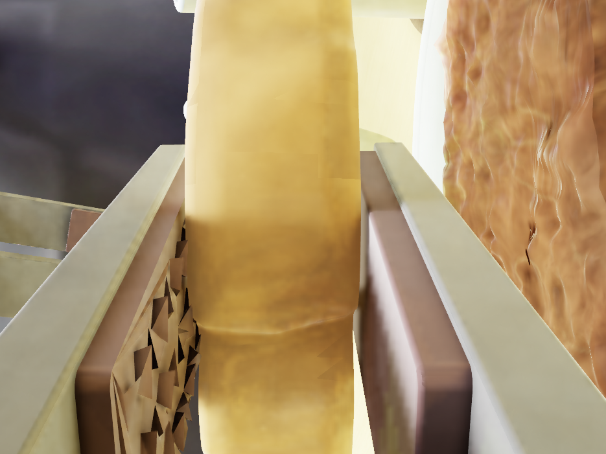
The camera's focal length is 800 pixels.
From the viewpoint of this shot, is the bread slice at (250, 246) under 1.5 inches away? (yes/no)
No
Point (142, 131) closer than point (201, 210)? (yes/no)
No
I need to know: is point (580, 258) over 2 inches from the camera? (yes/no)
Yes
